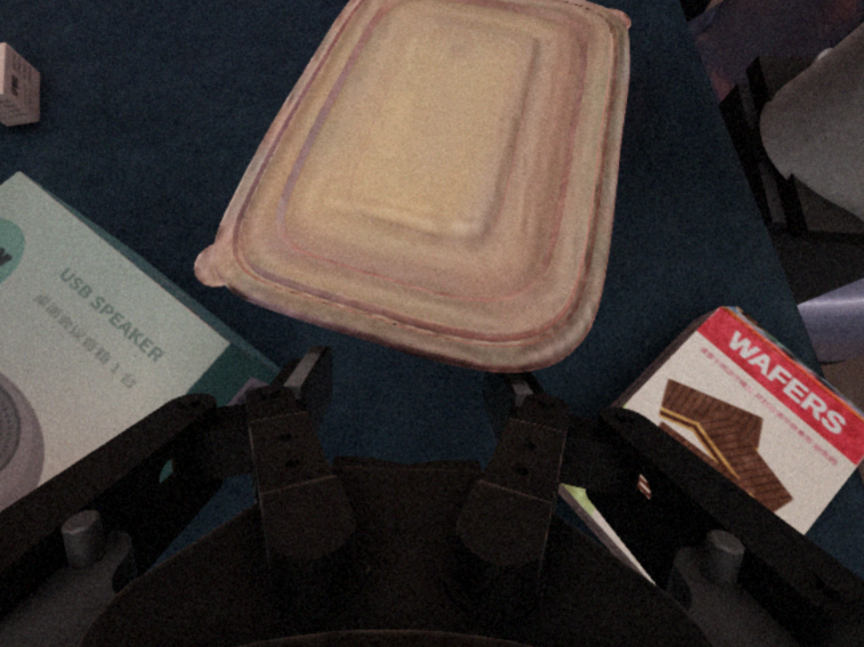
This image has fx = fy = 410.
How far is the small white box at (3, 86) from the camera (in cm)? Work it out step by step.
Physical span ≈ 6.7 cm
Edge pixels: (3, 42), (3, 125)
Span in pixels = 125 - 42 = 83 px
Distance = focal length × physical span / span in pixels = 410 × 6.7 / 83 = 33.1 cm
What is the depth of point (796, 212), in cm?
29.9
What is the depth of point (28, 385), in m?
0.178
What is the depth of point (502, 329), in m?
0.121
